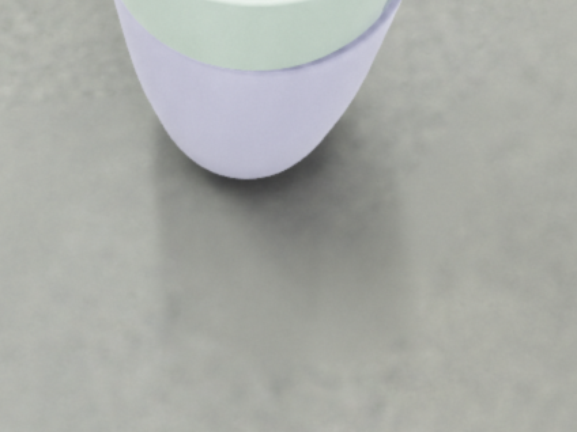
From where the picture was taken, the spot at pixel (x=27, y=218) is about 0.357 m away.
From where the picture was taken, the spot at pixel (x=414, y=371) is about 0.349 m away.
From where the picture was taken, the purple cup at (x=221, y=132) is about 0.303 m away.
